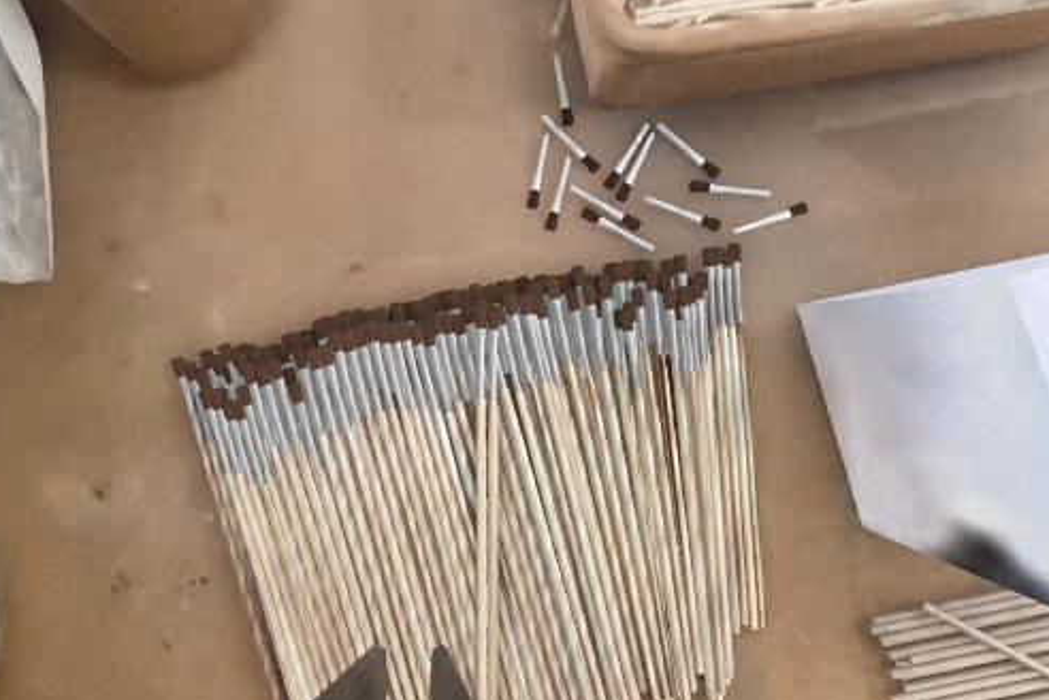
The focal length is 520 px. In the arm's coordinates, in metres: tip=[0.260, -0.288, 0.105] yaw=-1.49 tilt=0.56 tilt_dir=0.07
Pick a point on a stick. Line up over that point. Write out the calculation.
Stick: pixel (892, 696)
Where the gripper would land: (431, 529)
Offset right in the image ≈ 0.206 m
Offset up in the image ≈ -0.077 m
Image right, in the arm's axes = (cos(yaw), sin(yaw)) = (cos(-1.49), sin(-1.49)) = (0.081, -0.997)
Image up, in the arm's axes = (-sin(yaw), cos(yaw)) = (0.997, 0.081)
Move = offset right · image right + offset up · image up = 0.206 · (0.081, -0.997) + (-0.077) · (0.997, 0.081) = (-0.060, -0.212) m
Goal = tip + move = (0.260, -0.288) + (-0.060, -0.212) = (0.200, -0.500) m
Length of the move = √((-0.060)² + (-0.212)²) = 0.220 m
Already lined up (within 0.02 m)? 0.220 ≥ 0.02, so no
